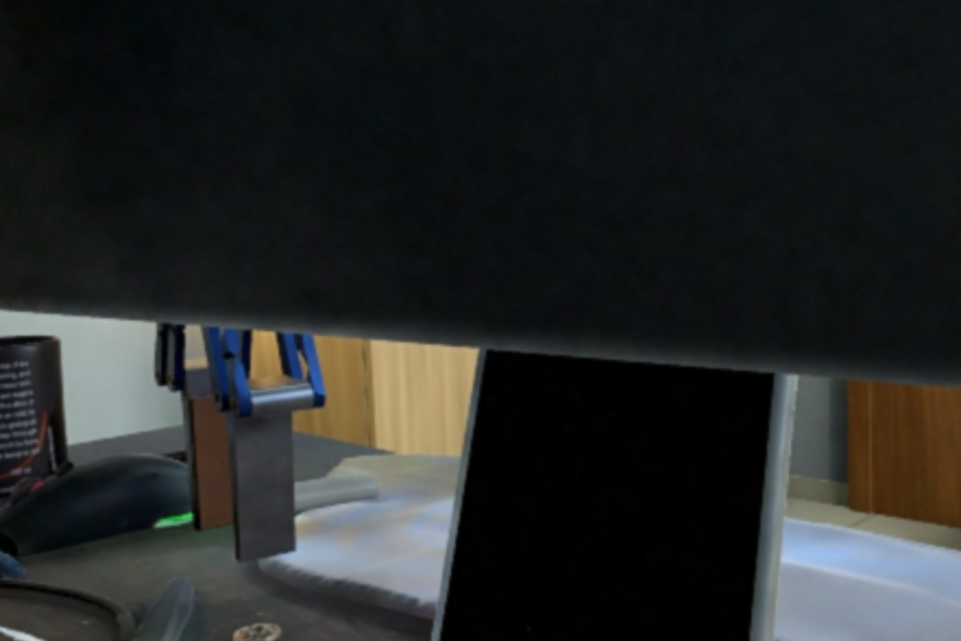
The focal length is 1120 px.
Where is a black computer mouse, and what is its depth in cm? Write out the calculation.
Position in the image: (25, 526)
Endpoints: (78, 464), (94, 540)
Span in pixels = √((94 - 78)² + (540 - 464)²) = 78 px
Physical span ≈ 4.3 cm
Depth = focal length · physical span / span in pixels = 1120 · 4.3 / 78 = 61.7 cm
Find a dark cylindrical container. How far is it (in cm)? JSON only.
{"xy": [20, 395], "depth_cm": 69.8}
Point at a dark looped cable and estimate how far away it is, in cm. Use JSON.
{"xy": [120, 615], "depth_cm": 46.6}
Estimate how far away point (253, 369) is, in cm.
213.2
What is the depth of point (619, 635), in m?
0.234
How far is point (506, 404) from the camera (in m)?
0.264
